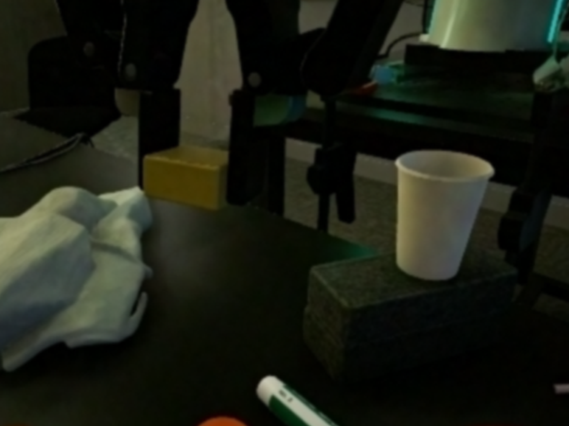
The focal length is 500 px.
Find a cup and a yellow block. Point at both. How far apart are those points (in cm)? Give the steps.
Cup: pixel (443, 216), depth ≈ 29.6 cm
Yellow block: pixel (198, 187), depth ≈ 17.6 cm
Offset across the image ≈ 14.1 cm
Depth offset = 29.6 - 17.6 = 12.0 cm
Distance = sqrt(offset across the image^2 + depth offset^2) = sqrt(14.1^2 + 12.0^2) = 18.5 cm
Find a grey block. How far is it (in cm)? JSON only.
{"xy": [363, 356], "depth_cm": 31.6}
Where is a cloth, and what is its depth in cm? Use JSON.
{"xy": [34, 285], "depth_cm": 33.7}
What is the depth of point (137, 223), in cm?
49.7
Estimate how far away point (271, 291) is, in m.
0.425
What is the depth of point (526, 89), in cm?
63.6
